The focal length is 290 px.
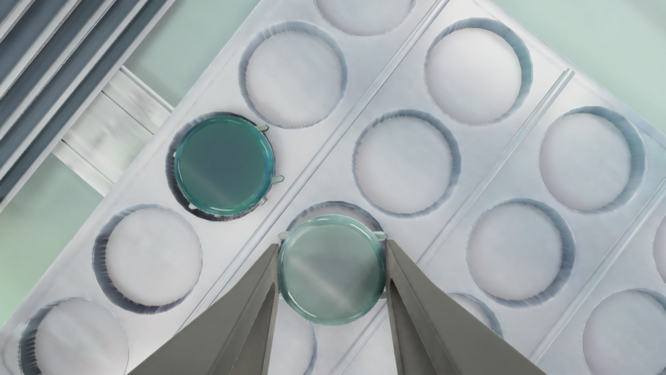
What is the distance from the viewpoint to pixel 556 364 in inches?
5.35

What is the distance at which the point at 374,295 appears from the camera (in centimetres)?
11.5

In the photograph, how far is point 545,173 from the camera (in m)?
0.14

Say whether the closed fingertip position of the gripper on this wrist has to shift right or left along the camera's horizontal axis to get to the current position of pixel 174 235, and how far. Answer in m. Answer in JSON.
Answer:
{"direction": "left", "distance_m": 0.077}

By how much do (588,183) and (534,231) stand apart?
0.04m

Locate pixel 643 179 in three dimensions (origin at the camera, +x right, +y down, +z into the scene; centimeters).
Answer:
(14.6, -0.4, 13.7)

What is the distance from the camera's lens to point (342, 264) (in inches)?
4.51

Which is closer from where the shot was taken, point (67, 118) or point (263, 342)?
point (263, 342)

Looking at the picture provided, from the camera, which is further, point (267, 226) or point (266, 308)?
point (267, 226)

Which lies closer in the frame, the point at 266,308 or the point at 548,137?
the point at 266,308

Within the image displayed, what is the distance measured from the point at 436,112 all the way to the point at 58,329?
0.686ft

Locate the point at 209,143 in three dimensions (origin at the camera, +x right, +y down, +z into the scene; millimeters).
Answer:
(-54, -19, 128)

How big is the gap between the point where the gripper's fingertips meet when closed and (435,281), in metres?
0.05

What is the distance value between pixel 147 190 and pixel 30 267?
5.75 inches

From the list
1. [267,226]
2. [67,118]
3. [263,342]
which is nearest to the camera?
[263,342]

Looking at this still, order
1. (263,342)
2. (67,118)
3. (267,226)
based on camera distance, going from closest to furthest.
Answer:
(263,342)
(267,226)
(67,118)

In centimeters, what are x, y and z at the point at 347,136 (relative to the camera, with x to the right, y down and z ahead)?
(0.7, -2.4, 13.7)

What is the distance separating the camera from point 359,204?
0.14 meters

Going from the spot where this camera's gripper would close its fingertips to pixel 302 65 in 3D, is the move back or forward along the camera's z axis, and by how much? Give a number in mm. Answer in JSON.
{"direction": "forward", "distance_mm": 21}

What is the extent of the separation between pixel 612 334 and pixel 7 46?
312mm

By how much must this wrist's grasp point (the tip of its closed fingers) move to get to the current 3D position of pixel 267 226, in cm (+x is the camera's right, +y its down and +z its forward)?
(-3.0, -0.9, 1.4)

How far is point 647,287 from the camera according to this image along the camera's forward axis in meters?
0.14

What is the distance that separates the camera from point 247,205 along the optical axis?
0.13 metres

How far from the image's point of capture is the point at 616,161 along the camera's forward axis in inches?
5.61

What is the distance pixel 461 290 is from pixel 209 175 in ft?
0.41

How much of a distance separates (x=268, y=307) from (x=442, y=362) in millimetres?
65

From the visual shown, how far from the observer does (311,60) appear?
143 mm
